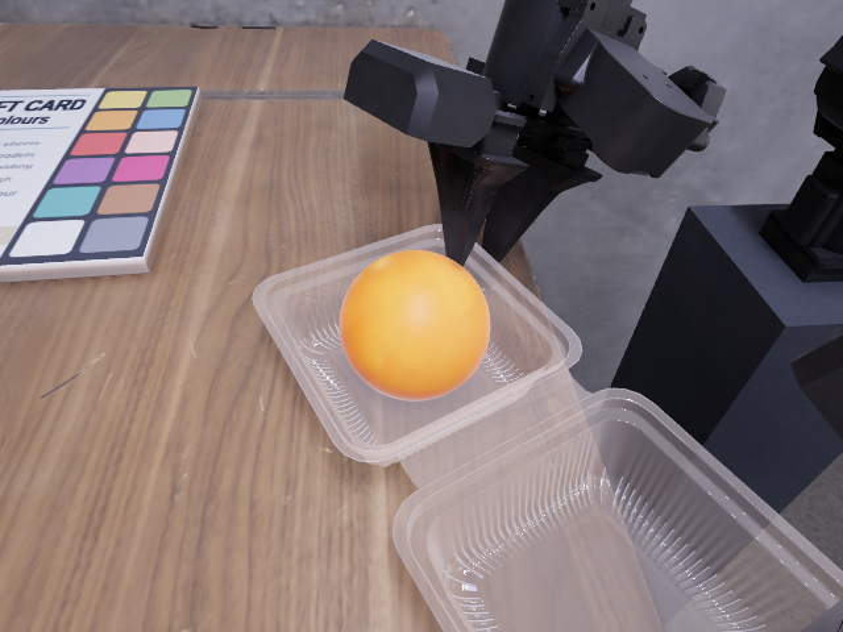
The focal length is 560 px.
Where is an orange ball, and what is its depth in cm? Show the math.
Pixel: (422, 353)
Edge pixels: (414, 250), (414, 401)
Span in the image = 401 - 250 = 151 px
True span: about 7.2 cm
Depth = focal length * true span / span in the image = 560 * 7.2 / 151 = 26.7 cm
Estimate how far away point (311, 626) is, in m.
0.218
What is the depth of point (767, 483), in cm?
51.1
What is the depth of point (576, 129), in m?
0.294
